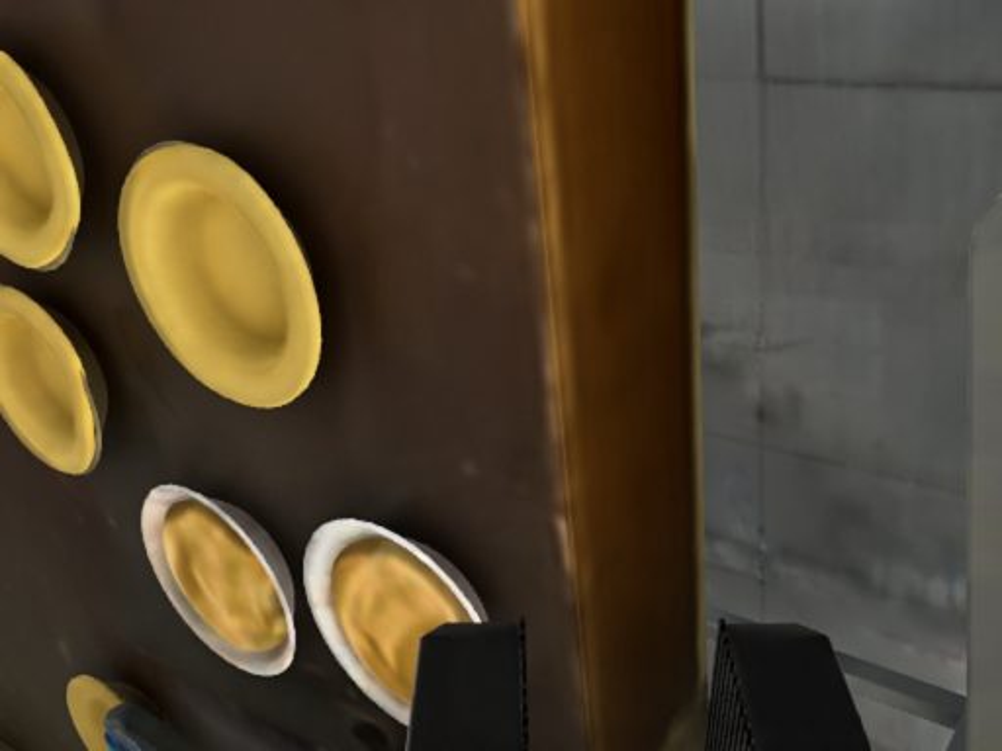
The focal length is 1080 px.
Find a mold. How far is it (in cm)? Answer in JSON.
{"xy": [249, 595], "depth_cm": 35.4}
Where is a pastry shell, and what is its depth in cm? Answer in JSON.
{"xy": [53, 425], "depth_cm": 40.1}
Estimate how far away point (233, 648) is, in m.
0.38
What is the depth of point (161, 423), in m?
0.37
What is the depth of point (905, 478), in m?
1.14
